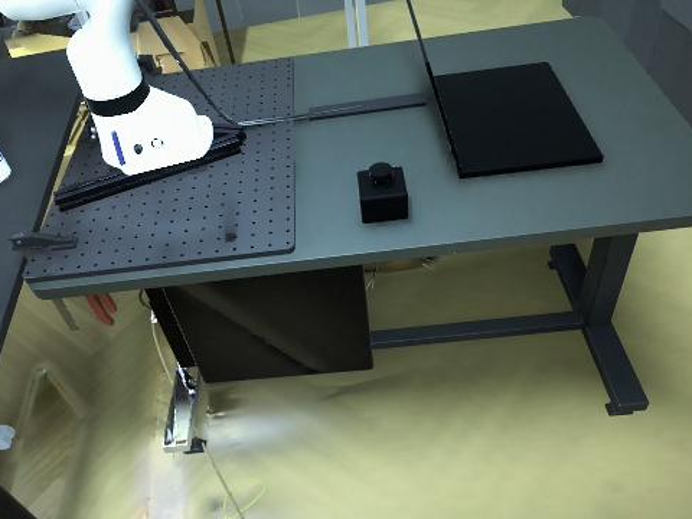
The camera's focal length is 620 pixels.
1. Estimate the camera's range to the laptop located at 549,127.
1.169 m
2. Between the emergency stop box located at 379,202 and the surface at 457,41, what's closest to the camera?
the emergency stop box located at 379,202
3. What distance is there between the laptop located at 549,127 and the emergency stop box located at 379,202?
0.385 m
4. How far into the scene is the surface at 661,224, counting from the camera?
1.011 m
